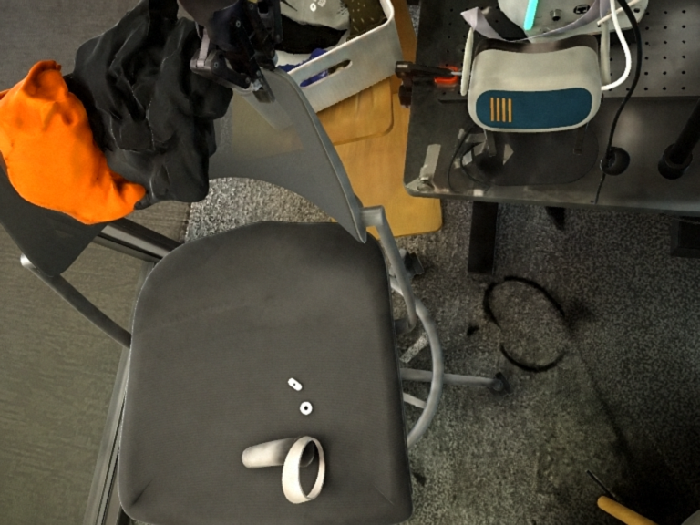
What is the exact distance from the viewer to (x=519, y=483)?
1574 millimetres

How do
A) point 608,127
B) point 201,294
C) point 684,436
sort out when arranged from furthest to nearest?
point 684,436
point 201,294
point 608,127

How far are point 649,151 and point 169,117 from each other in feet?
2.269

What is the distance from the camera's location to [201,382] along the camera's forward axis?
1.048 metres

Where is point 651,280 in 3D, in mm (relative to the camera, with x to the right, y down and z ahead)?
(765, 45, 1591)

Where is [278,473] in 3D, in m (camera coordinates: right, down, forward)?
(-0.113, 0.333, 0.990)

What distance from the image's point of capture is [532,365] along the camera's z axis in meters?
1.624

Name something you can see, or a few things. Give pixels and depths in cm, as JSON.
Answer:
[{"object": "clamp", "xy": [405, 91], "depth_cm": 110.5}, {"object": "hand controller", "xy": [298, 447], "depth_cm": 90.6}, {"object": "headset", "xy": [544, 77], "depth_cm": 76.6}, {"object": "orange garment", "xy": [69, 184], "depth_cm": 79.8}, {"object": "white plastic storage bin", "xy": [384, 44], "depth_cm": 104.5}]

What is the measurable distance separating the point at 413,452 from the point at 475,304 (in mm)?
426

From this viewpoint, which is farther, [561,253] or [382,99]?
[561,253]

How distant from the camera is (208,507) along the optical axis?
1007 millimetres

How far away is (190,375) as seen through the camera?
1.055 meters

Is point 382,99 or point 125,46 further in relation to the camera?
point 382,99

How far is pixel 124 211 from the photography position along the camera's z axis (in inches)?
32.68

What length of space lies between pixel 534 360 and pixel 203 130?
1.191m

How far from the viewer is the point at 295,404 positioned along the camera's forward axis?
0.997m

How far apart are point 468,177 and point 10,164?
649 millimetres

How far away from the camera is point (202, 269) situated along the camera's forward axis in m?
1.098
